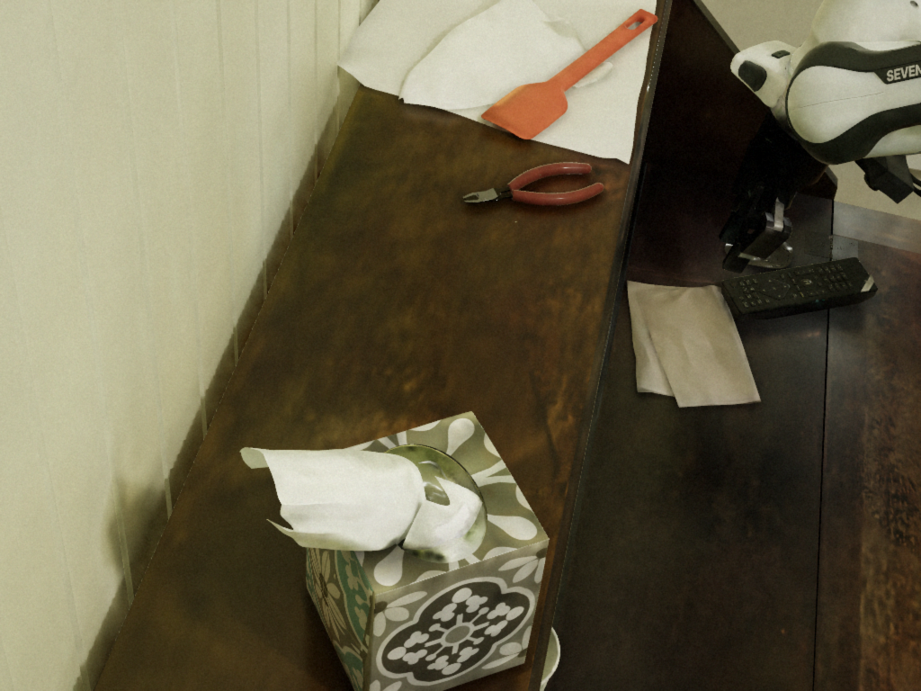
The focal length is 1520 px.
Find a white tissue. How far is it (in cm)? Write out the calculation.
Pixel: (379, 491)
Edge pixels: (331, 549), (333, 449)
Span in pixels = sqrt((333 - 331)**2 + (549 - 449)**2) = 100 px
Real span ~ 5.8 cm
Depth = focal length * real span / span in pixels = 1520 * 5.8 / 100 = 88.2 cm
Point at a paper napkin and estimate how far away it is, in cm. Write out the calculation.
Pixel: (671, 346)
Edge pixels: (634, 347), (740, 337)
Span in pixels = sqrt((740 - 634)**2 + (347 - 337)**2) = 106 px
Real span ~ 11.5 cm
Depth = focal length * real span / span in pixels = 1520 * 11.5 / 106 = 164.9 cm
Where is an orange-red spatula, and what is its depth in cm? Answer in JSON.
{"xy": [539, 105], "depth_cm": 141.4}
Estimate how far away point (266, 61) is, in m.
1.177
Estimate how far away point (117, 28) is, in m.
0.847
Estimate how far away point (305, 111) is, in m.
1.340
